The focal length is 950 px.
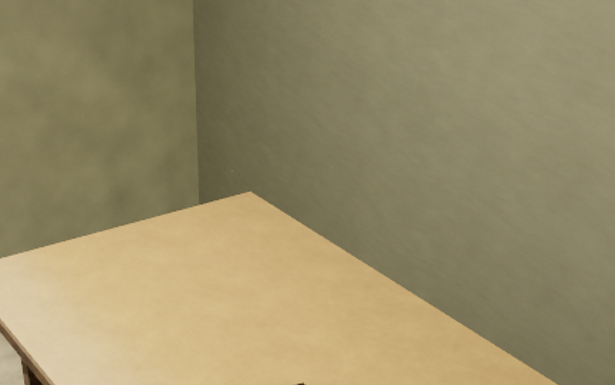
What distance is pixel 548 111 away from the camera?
106.43 inches

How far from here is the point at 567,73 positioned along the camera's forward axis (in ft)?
8.603

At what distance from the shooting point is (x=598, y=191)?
261.8cm

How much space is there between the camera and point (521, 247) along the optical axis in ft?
9.522

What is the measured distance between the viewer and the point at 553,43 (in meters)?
2.641

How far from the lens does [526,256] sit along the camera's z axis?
2895 mm

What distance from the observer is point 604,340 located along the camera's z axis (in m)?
2.712

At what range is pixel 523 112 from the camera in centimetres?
278.2
